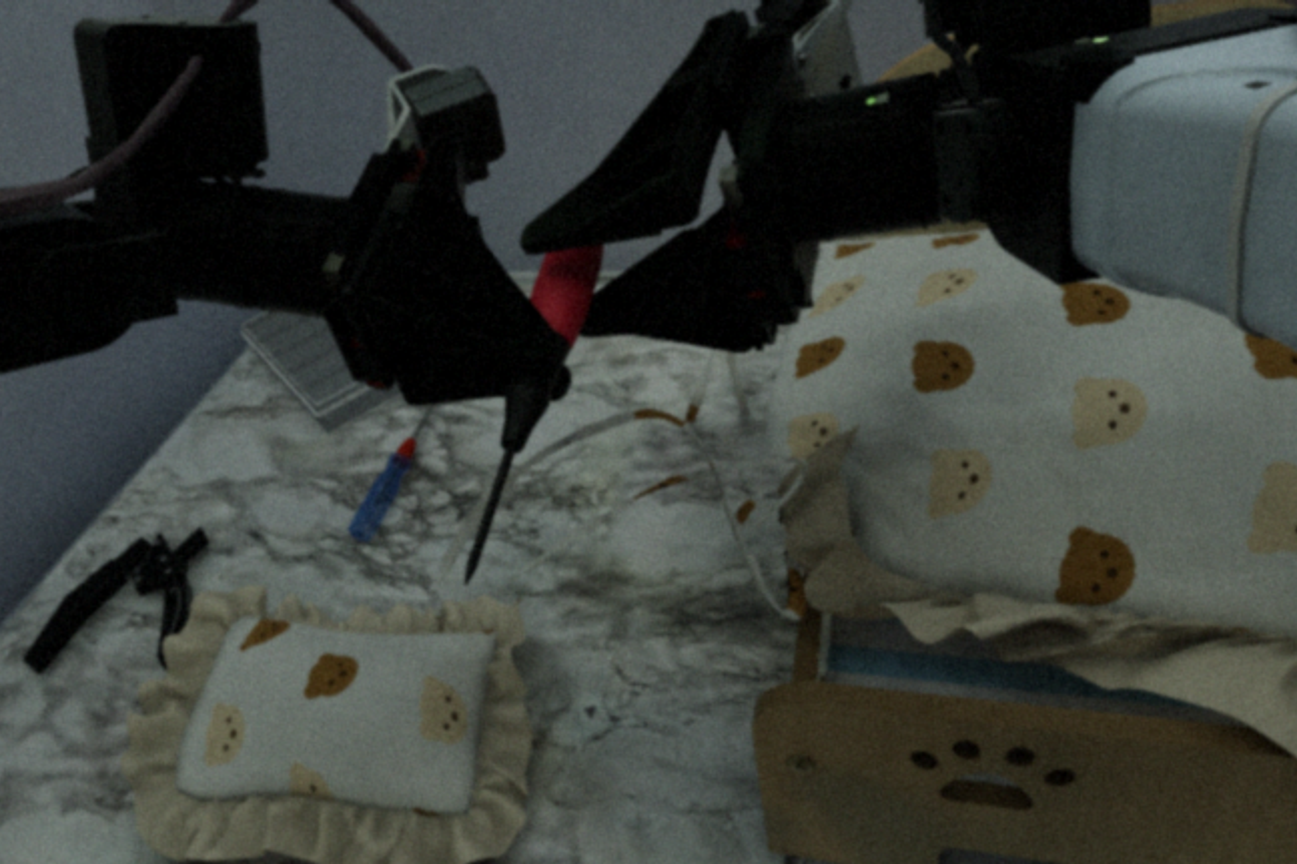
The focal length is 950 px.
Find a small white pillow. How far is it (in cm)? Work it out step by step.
Location: (223, 780)
Endpoints: (126, 721), (533, 732)
Size in pixels = √((533 - 126)² + (732 - 721)²) = 407 px
Real size ≈ 27.1 cm
Depth = focal length × real size / size in pixels = 950 × 27.1 / 407 = 63.3 cm
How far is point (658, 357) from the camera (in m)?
0.890
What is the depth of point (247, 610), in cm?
69.4
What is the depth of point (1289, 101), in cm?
18.3
